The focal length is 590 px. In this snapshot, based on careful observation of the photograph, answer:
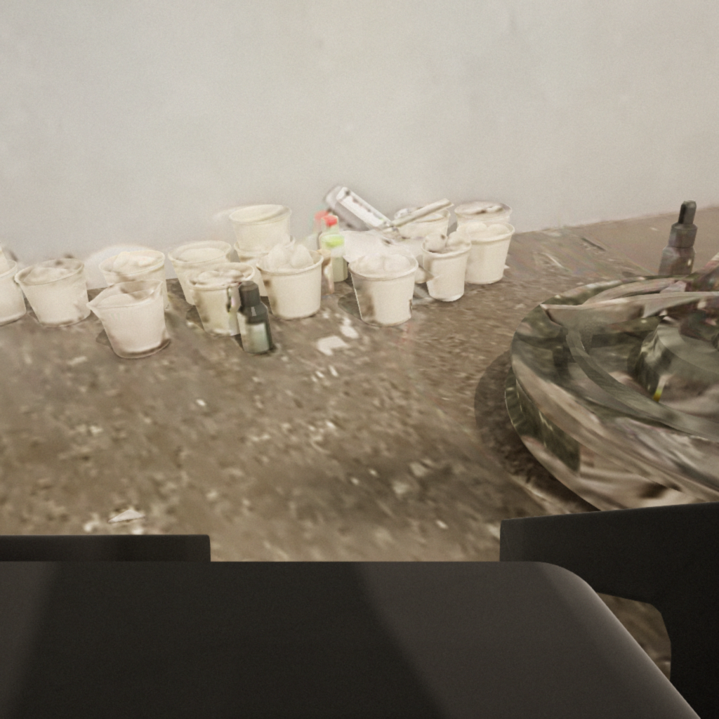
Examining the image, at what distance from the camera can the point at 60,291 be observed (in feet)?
1.75

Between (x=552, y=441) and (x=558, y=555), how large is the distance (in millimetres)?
225

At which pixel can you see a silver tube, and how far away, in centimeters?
(365, 208), 61.4 centimeters

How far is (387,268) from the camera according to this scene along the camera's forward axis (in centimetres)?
49.5

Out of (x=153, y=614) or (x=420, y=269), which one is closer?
(x=153, y=614)

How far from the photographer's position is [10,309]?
0.56 meters

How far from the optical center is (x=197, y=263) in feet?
1.79

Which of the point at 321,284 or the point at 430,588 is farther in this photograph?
the point at 321,284

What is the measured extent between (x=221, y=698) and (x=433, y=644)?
0.01 metres

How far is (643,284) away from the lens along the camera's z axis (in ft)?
1.27

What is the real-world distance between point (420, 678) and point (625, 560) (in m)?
0.05

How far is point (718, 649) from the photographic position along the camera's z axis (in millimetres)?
52

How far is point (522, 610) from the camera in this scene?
3.6 centimetres

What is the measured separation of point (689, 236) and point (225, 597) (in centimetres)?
53.7

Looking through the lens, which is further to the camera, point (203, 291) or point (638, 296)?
point (203, 291)

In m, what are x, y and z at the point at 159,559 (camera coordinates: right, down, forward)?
(-0.031, 0.031, 0.091)

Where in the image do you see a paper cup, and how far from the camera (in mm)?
(46,289), 527 mm

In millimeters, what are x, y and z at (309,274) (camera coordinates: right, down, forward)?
(-43, -74, 513)

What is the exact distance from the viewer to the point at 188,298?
1.882 ft
